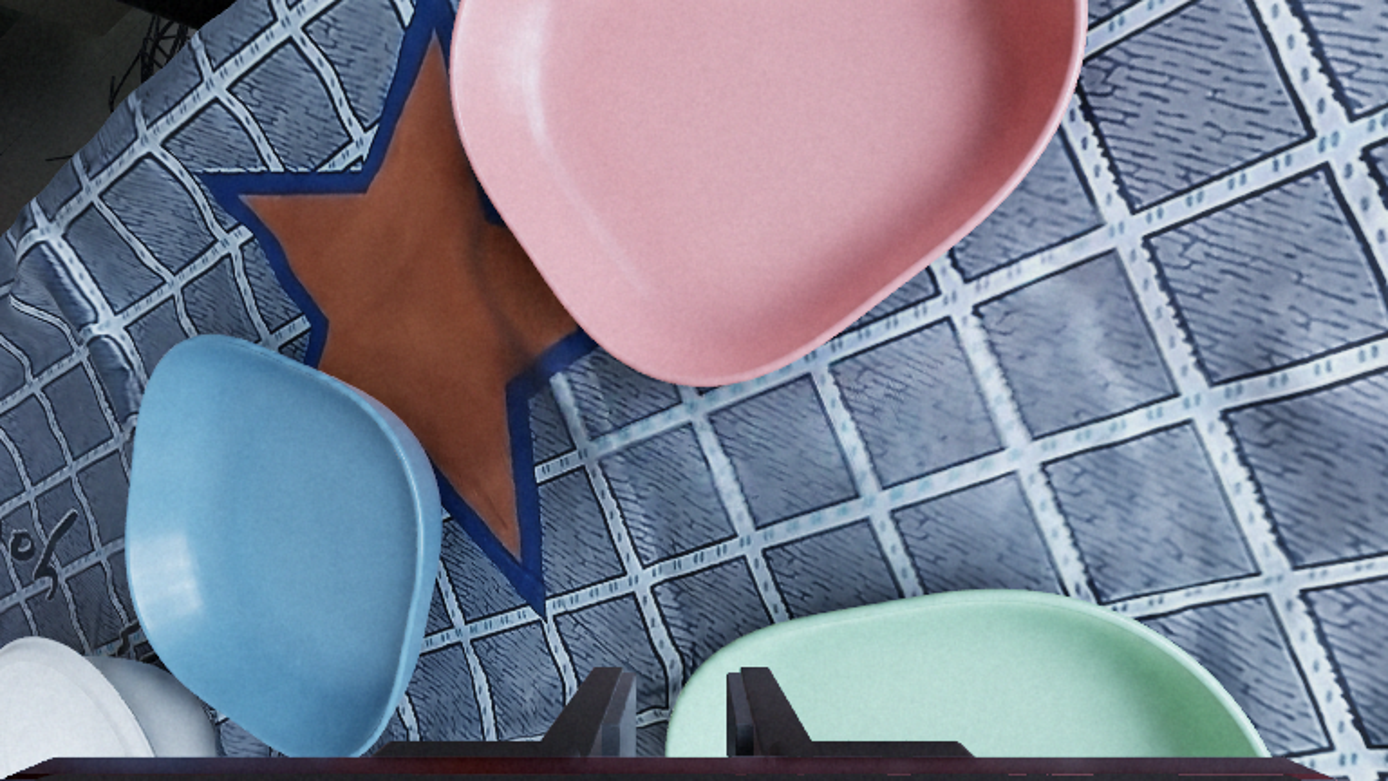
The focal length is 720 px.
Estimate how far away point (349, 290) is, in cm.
26.7
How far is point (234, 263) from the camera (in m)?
0.289
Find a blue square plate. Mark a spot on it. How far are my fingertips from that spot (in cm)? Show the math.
Where the fingertips would meet: at (681, 735), depth ~ 15.6 cm
Blue square plate: at (266, 487), depth ~ 29.1 cm
Ahead = object depth - fingertip depth = 29.1 - 15.6 = 13.5 cm
Right of the fingertips ~ -17.0 cm
Down from the fingertips ~ -3.6 cm
Total distance = sqrt(ahead**2 + right**2 + down**2) = sqrt(13.5**2 + (-17.0)**2 + (-3.6)**2) = 22.0 cm
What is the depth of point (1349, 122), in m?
0.147
